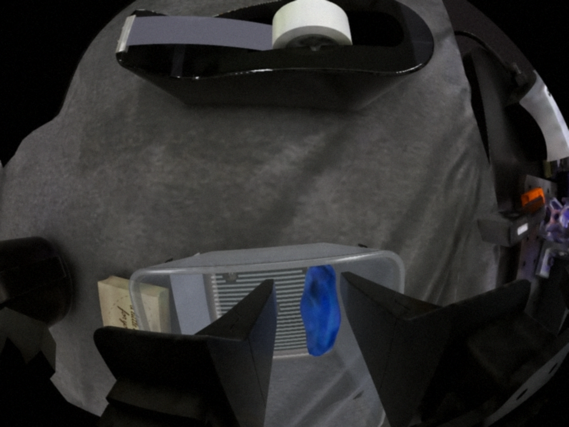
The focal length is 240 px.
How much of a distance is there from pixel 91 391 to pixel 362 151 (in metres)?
0.36

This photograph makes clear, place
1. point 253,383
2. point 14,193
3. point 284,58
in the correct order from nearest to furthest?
1. point 253,383
2. point 284,58
3. point 14,193

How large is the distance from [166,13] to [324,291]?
0.810 ft

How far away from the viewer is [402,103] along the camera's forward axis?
0.499 ft

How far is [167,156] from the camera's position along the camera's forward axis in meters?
0.15

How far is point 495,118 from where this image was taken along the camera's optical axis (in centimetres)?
15.5

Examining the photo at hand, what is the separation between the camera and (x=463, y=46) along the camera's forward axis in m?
0.87

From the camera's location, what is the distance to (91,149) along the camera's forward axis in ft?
0.47

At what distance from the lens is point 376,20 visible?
94mm

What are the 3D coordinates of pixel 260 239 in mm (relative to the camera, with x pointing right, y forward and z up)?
(-15, 152, -16)

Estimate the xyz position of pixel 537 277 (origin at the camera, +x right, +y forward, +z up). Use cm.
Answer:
(28.0, 15.5, -7.0)

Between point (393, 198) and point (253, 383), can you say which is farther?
point (393, 198)

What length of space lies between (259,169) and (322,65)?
7.6 cm

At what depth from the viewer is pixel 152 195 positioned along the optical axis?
14.6 cm

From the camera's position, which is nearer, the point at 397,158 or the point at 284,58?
the point at 284,58

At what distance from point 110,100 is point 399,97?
223 mm

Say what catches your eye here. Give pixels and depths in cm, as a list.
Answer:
- black tape dispenser [175, 66]: 10.1 cm

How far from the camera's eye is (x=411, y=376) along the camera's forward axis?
4.7 cm
